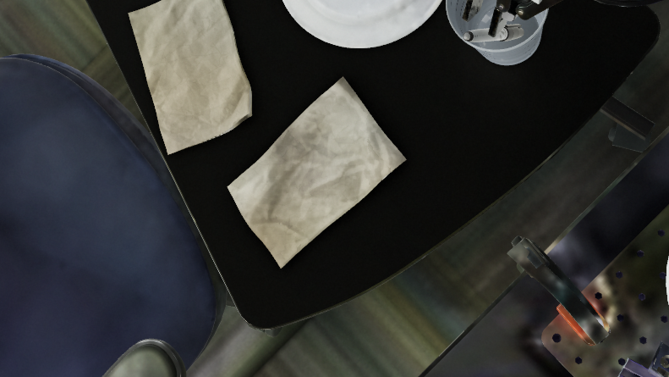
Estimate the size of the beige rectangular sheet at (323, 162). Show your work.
Real size: about 16.4 cm
Edge pixels: (249, 226), (374, 119)
Apparent size = sqrt((374 - 249)^2 + (226 - 119)^2) = 165 px
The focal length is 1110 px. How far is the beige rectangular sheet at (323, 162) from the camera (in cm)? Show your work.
Distance from the camera = focal length * real size / apparent size = 1110 * 16.4 / 165 = 110.3 cm
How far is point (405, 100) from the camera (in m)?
1.113
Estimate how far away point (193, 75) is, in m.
1.166
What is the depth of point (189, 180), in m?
1.149
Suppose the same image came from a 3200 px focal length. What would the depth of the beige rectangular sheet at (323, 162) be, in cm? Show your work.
Distance from the camera = focal length * real size / apparent size = 3200 * 16.4 / 165 = 318.1 cm
